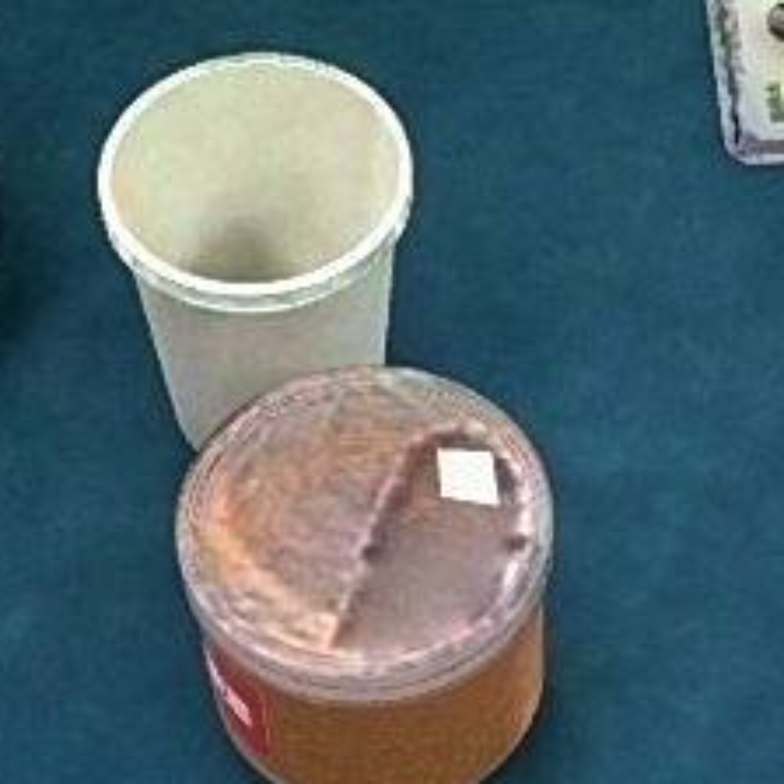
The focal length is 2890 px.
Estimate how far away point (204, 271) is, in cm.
74.1
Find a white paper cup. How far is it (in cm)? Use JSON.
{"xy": [278, 257], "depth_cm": 74.6}
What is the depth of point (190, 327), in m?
0.68
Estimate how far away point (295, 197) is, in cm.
72.7
